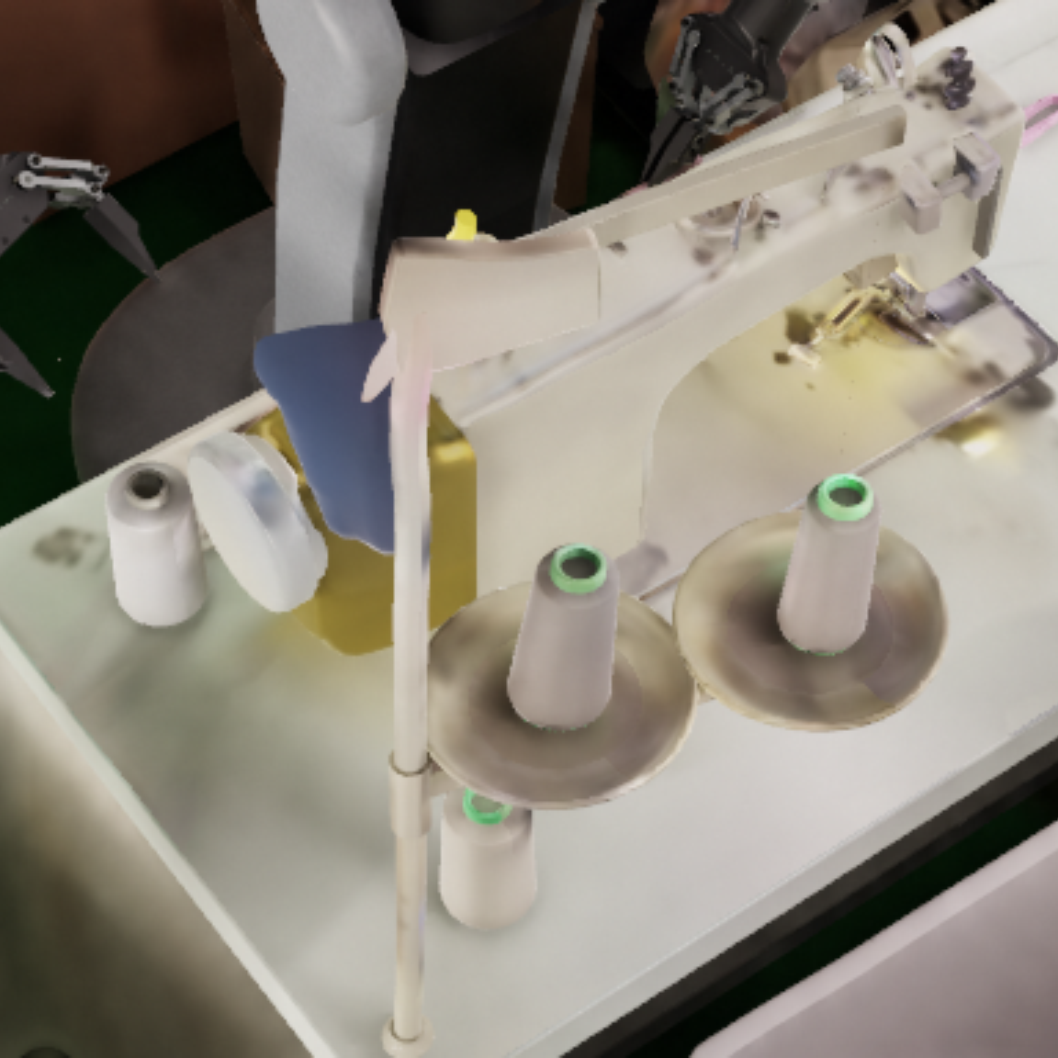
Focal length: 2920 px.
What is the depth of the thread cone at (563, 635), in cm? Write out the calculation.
True size ~ 4.7 cm
Edges: (521, 632), (613, 640)
Size in pixels = sqrt((613 - 521)**2 + (640 - 632)**2) = 92 px
Distance = focal length * true size / size in pixels = 2920 * 4.7 / 92 = 149.2 cm
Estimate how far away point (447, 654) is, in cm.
154.9
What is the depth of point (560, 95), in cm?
227.4
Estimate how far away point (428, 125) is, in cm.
218.2
